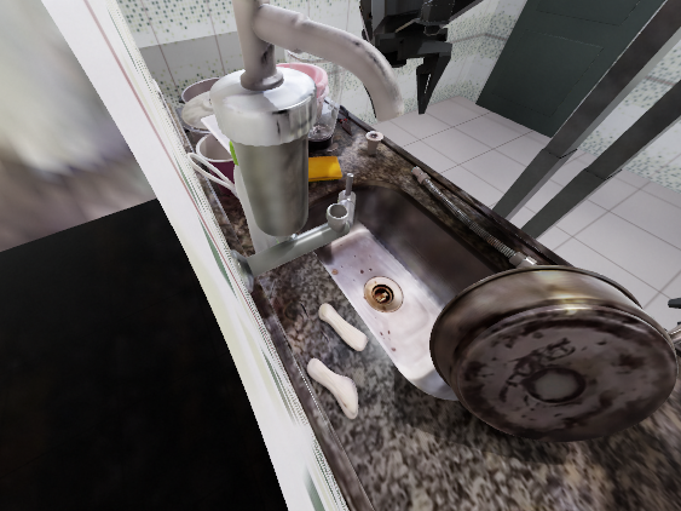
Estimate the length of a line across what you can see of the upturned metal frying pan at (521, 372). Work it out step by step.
Actual span ≈ 19.4 cm
Opposite edges: (525, 438), (584, 269)
Span in the image = sqrt((584 - 525)^2 + (438 - 269)^2) = 179 px
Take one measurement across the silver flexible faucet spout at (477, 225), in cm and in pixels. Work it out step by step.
Actual span ≈ 28.8 cm
Opposite edges: (411, 170), (520, 261)
Span in the image = sqrt((520 - 411)^2 + (261 - 170)^2) = 142 px
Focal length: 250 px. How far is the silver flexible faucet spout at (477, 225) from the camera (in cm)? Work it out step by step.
Depth = focal length * actual span / span in the image = 250 * 28.8 / 142 = 50.7 cm
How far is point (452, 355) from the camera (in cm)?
26.3
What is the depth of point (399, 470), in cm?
28.8
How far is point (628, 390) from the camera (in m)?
0.23
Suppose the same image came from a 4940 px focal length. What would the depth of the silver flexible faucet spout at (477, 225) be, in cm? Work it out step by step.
Depth = focal length * actual span / span in the image = 4940 * 28.8 / 142 = 1001.9 cm
